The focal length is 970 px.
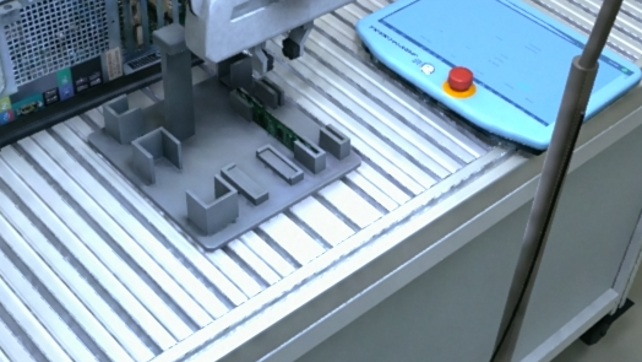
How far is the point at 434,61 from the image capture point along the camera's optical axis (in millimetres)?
1144

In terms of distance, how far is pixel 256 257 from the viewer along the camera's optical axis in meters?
0.96

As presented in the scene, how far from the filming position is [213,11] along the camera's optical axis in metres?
0.88

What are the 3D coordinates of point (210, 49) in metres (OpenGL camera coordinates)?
(-0.101, 0.120, -0.904)

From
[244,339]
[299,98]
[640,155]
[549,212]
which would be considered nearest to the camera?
[549,212]

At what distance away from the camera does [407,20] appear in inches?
47.47

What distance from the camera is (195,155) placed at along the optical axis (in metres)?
1.05

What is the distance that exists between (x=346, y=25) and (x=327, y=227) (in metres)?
0.36

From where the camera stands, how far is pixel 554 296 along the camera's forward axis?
4.809 feet

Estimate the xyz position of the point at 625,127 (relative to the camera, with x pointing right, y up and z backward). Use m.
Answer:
(0.389, 0.069, -1.227)

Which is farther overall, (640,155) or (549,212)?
(640,155)

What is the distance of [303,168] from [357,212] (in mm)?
81

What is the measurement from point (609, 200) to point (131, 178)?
72.2 centimetres

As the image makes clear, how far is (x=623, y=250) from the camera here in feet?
5.19

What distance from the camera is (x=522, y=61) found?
1.15 metres

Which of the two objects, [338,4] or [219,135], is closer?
[338,4]

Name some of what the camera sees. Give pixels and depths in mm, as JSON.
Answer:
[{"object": "teach pendant", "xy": [455, 33], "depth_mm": 1189}, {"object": "grey parts holder tray", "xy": [201, 166], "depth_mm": 1038}, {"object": "ram", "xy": [278, 127], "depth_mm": 1057}]

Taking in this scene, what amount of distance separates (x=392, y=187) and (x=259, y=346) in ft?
0.79
